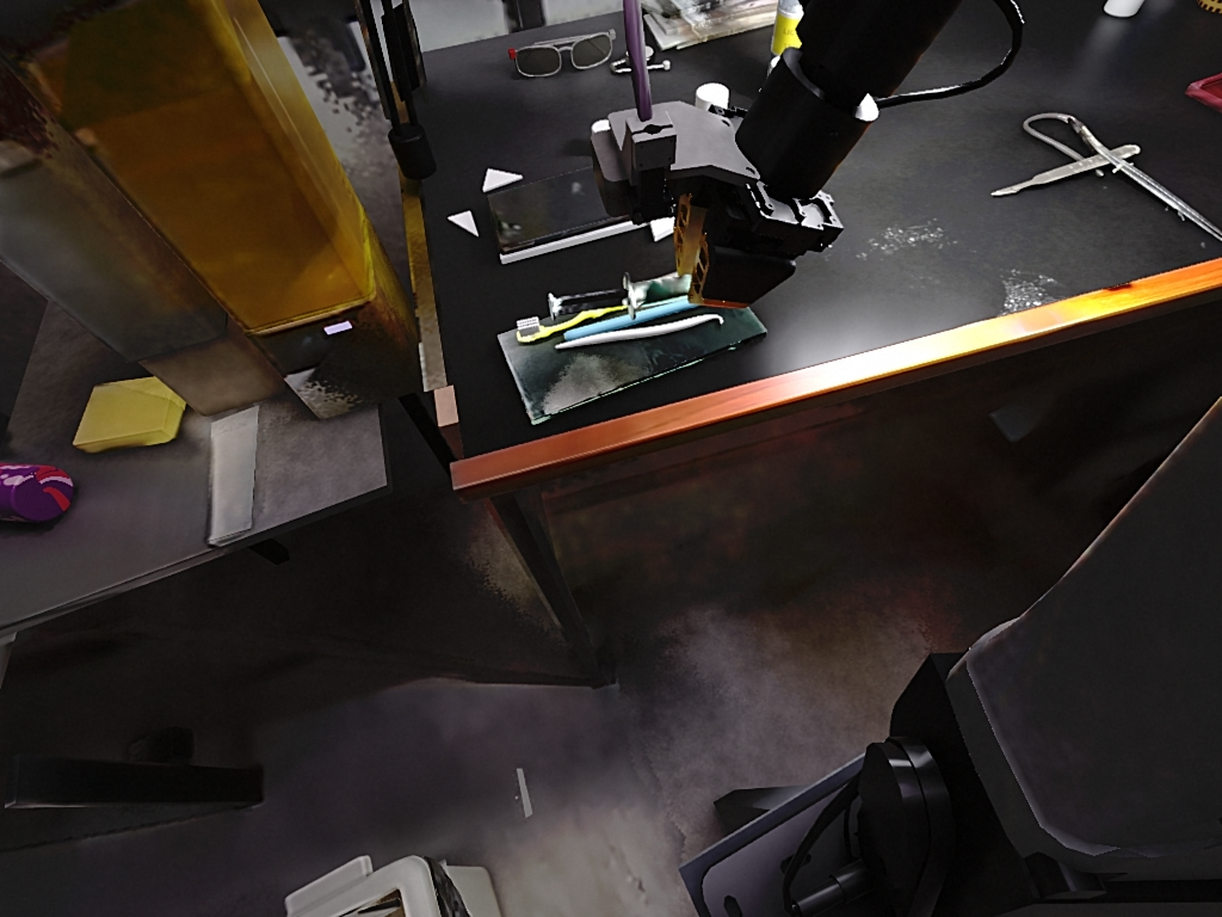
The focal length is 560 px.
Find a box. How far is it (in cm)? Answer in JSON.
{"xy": [337, 376], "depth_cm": 65.0}
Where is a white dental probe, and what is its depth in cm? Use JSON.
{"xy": [608, 336], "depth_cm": 43.7}
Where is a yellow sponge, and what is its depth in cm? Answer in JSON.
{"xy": [148, 408], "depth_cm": 69.8}
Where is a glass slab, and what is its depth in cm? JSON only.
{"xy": [547, 383], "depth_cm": 42.5}
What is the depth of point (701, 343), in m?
0.434
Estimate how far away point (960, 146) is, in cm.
55.2
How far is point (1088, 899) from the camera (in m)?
0.132
